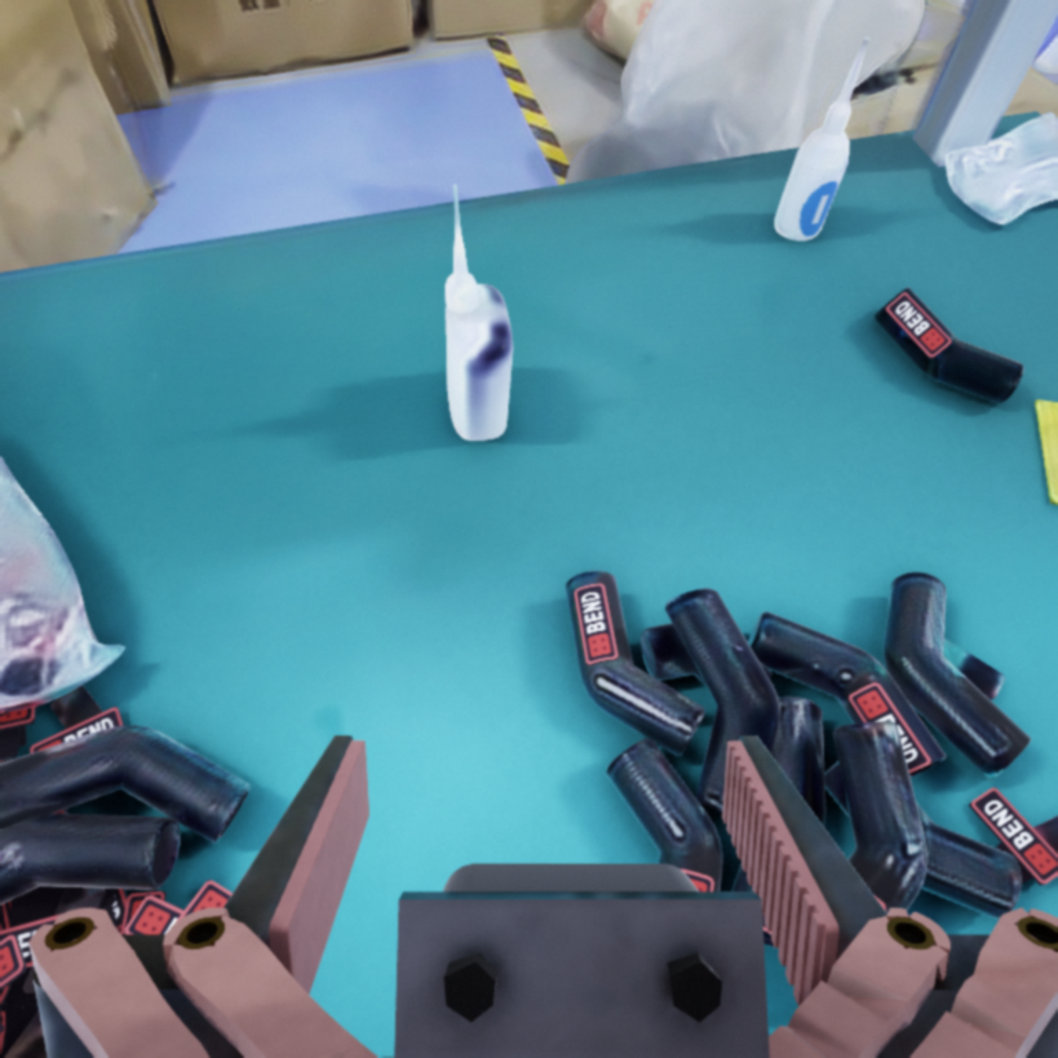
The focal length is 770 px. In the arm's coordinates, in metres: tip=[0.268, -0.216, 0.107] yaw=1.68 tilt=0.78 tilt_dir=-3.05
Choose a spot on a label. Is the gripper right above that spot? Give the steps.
Label: pixel (1018, 838)
Spot straight below the gripper: (533, 838)
Error right in the picture: about 0.184 m
Error up in the picture: about -0.001 m
Picture right, in the arm's axes = (cos(yaw), sin(yaw)) = (cos(1.68), sin(1.68)) = (-0.109, 0.994)
Picture up, in the arm's axes = (-sin(yaw), cos(yaw)) = (-0.994, -0.109)
Move = error right * picture right + error up * picture up = 0.184 * (-0.109, 0.994) + (-0.001) * (-0.994, -0.109) = (-0.019, 0.183) m
New position = tip + move = (0.268, -0.216) + (-0.019, 0.183) = (0.249, -0.033) m
Length of the move = sqrt((-0.019)^2 + 0.183^2) = 0.184 m
Lined up (within 0.02 m)? 0.184 >= 0.02, so no
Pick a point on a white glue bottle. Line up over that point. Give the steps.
White glue bottle: pixel (471, 400)
Spot straight below the gripper: (533, 838)
Error right in the picture: about -0.028 m
Error up in the picture: about 0.190 m
Picture right, in the arm's axes = (cos(yaw), sin(yaw)) = (cos(1.68), sin(1.68)) = (-0.109, 0.994)
Picture up, in the arm's axes = (-sin(yaw), cos(yaw)) = (-0.994, -0.109)
Move = error right * picture right + error up * picture up = -0.028 * (-0.109, 0.994) + 0.190 * (-0.994, -0.109) = (-0.186, -0.049) m
New position = tip + move = (0.268, -0.216) + (-0.186, -0.049) = (0.082, -0.265) m
Length of the move = sqrt((-0.186)^2 + (-0.049)^2) = 0.192 m
Lined up to begin with (within 0.02 m)? 0.192 >= 0.02, so no
